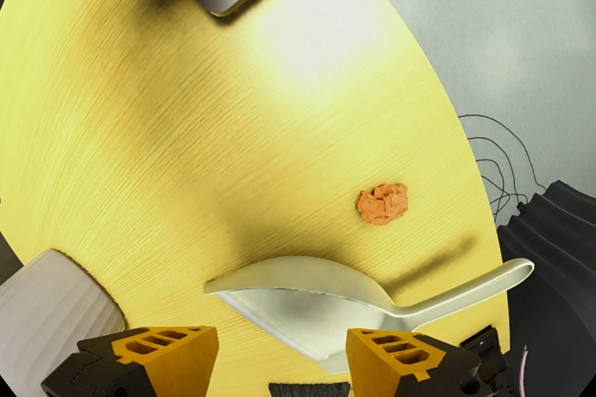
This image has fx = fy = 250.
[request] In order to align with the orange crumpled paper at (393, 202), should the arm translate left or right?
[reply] Right
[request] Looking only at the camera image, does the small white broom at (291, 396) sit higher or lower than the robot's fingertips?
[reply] Lower
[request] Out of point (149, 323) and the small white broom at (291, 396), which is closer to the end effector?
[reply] Point (149, 323)
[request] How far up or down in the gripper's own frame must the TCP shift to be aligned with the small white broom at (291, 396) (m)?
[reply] Down: 0.317 metres
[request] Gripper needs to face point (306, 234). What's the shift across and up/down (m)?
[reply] Right: 0.016 metres, up: 0.028 metres
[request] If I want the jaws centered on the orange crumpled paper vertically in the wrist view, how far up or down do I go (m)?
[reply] Up: 0.061 metres
